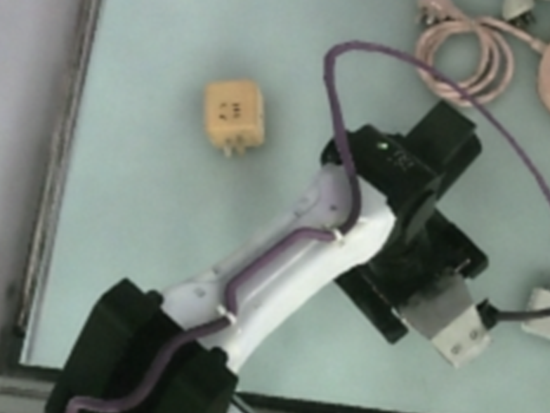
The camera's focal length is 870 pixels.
- camera range to the pink coiled cable at (437, 5) (centimeters): 97.6
- the yellow plug adapter at (227, 102) distance from viewpoint (centimeters): 95.6
- camera range to the surface at (319, 213) (centimeters): 57.5
- the surface at (532, 121) depth estimate (centimeters): 95.8
